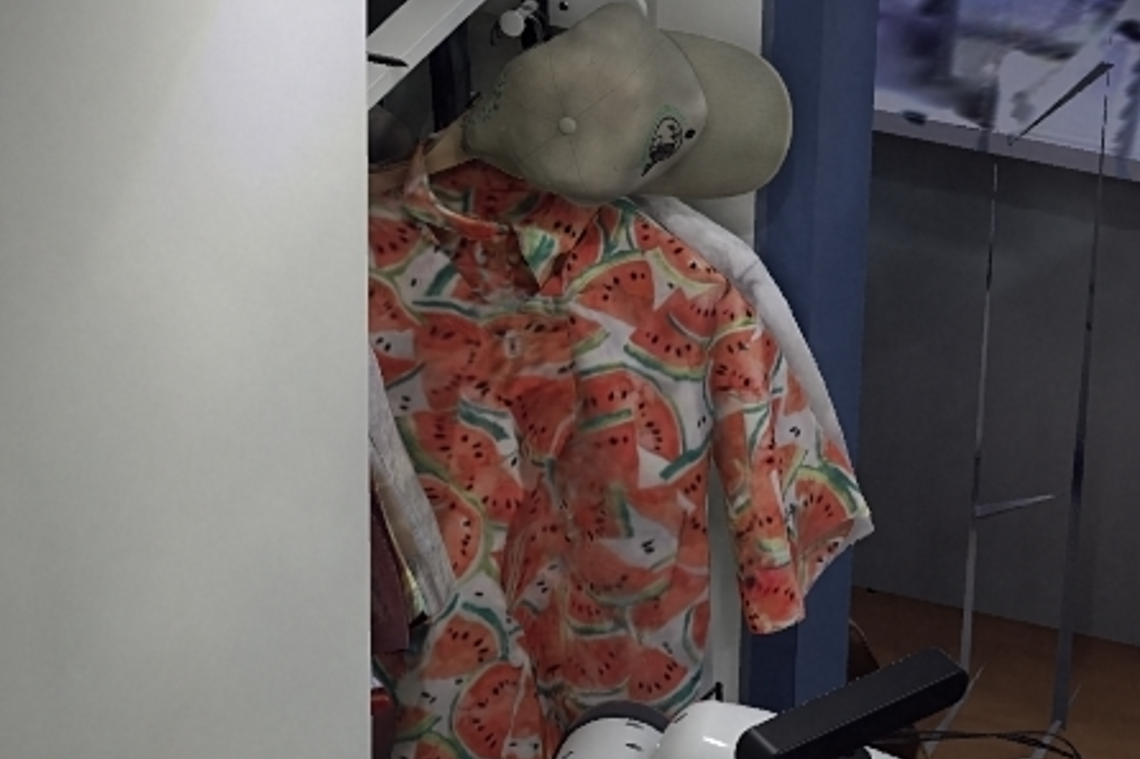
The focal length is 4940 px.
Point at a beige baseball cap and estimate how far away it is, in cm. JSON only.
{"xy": [561, 139], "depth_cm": 386.3}
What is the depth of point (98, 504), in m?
3.02
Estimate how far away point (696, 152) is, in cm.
393.2
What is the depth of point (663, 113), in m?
3.88
